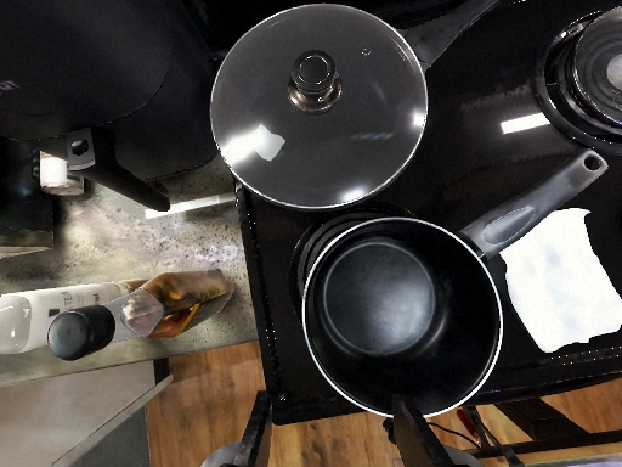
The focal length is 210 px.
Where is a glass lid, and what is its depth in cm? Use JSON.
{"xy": [324, 83], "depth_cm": 21.5}
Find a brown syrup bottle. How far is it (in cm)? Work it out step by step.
Location: (180, 304)
Opposite edges: (153, 278), (180, 333)
Size in the image = √((180 - 153)² + (333 - 278)²) = 61 px
Actual size ≈ 7.4 cm
Distance = focal length × actual size / size in the image = 210 × 7.4 / 61 = 25.5 cm
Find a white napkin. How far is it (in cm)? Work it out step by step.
Location: (559, 282)
Opposite edges: (510, 299), (601, 266)
Size in the image = √((601 - 510)² + (299 - 266)²) = 97 px
Actual size ≈ 13.1 cm
Distance = focal length × actual size / size in the image = 210 × 13.1 / 97 = 28.4 cm
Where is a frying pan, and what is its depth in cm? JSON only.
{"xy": [461, 18], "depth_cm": 25.8}
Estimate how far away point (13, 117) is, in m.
0.220
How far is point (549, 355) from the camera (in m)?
0.283
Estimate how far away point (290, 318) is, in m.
0.313
